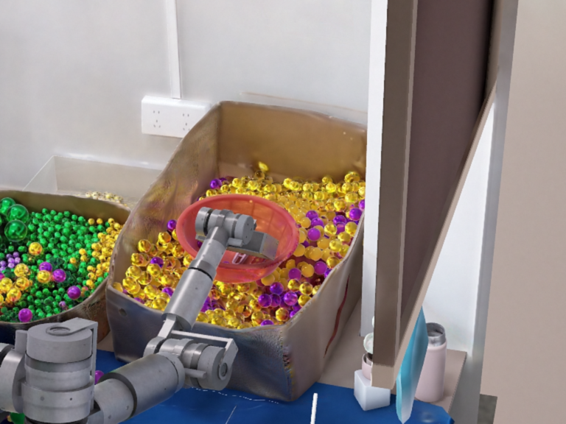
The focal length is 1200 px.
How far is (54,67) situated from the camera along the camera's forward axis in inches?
119.16

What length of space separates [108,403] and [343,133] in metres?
1.182

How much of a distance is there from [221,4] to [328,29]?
262 millimetres

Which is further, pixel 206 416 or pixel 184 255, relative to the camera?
pixel 184 255

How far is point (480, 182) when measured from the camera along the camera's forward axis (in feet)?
7.834

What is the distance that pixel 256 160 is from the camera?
2950mm

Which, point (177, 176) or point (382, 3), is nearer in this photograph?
point (382, 3)

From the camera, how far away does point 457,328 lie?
2.574 metres

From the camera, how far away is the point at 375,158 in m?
2.421

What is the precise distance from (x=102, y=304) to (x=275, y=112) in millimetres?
646

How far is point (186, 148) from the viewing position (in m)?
2.789

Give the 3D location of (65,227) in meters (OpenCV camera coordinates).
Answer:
(-0.498, 0.035, 2.752)

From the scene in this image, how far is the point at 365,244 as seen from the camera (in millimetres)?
2527

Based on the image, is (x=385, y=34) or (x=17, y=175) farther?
(x=17, y=175)

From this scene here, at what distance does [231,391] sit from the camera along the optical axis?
246.9cm

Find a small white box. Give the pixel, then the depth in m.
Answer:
(368, 394), 2.393 m

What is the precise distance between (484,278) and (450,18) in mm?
998

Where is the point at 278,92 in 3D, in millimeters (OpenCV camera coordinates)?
(-10, -292, 2931)
